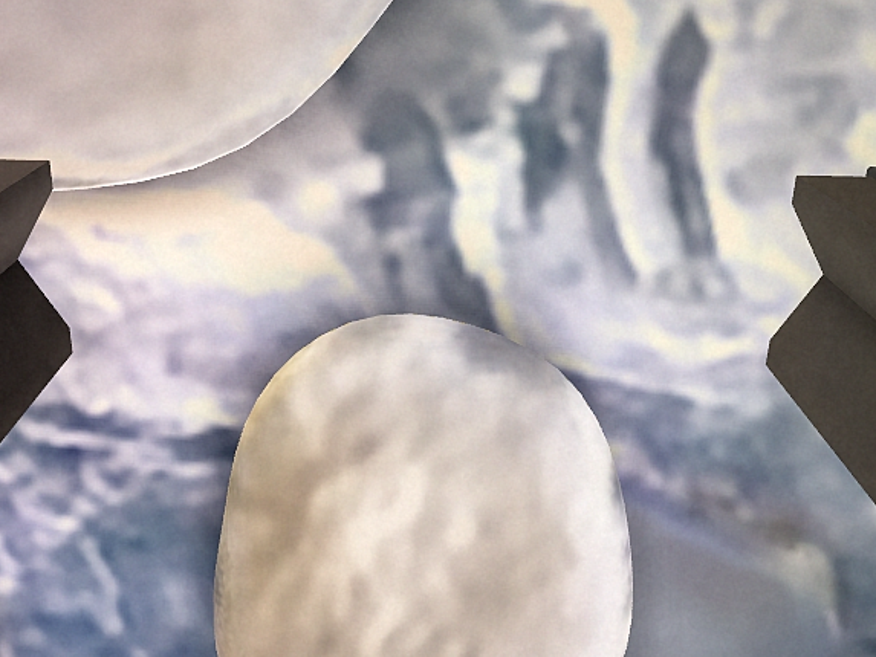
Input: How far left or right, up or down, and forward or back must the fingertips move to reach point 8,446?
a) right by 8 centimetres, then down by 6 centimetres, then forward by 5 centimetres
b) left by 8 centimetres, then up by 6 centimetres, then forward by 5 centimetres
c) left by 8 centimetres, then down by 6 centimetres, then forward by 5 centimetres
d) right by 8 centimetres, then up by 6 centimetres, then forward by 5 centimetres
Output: c
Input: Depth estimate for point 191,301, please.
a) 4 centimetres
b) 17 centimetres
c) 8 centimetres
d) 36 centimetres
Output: b
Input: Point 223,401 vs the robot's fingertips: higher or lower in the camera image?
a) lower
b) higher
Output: a
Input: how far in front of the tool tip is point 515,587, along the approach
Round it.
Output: 3 centimetres
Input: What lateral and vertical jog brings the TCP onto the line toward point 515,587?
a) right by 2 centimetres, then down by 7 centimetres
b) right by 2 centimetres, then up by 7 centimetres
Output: a
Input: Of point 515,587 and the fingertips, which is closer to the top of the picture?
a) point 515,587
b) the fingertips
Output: b
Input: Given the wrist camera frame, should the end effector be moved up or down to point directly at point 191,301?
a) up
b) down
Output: b
